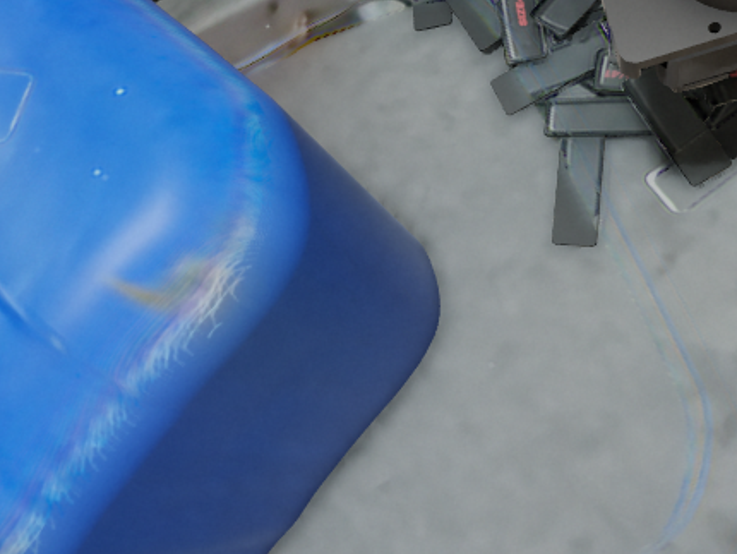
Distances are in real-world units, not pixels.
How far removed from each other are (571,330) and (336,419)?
131 millimetres

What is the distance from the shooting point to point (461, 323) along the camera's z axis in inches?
17.10

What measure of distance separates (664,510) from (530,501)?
63mm

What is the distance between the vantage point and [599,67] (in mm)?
431

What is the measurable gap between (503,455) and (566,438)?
0.110 feet

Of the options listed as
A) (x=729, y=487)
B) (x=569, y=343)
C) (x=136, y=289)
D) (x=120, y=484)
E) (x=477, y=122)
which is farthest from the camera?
(x=477, y=122)

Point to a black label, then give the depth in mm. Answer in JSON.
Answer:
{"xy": [532, 36], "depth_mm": 442}

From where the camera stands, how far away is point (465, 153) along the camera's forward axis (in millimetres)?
453

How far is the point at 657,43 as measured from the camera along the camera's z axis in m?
0.267

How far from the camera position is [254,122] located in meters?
0.251

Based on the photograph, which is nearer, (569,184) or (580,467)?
(580,467)

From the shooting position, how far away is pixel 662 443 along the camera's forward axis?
0.392 m

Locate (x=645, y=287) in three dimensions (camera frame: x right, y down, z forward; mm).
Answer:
(142, 5, 409)

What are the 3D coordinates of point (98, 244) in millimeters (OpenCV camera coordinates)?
(-78, -10, 232)

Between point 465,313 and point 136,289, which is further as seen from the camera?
point 465,313

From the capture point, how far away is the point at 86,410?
23.8 centimetres

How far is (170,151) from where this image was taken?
237 mm
